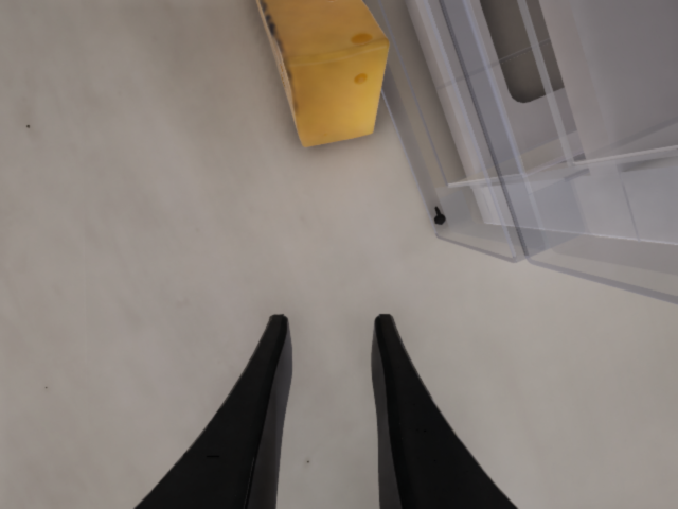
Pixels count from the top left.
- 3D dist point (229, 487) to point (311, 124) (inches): 5
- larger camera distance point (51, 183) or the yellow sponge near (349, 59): point (51, 183)
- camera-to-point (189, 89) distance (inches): 6
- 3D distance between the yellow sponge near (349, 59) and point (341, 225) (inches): 3
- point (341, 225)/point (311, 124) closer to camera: point (311, 124)
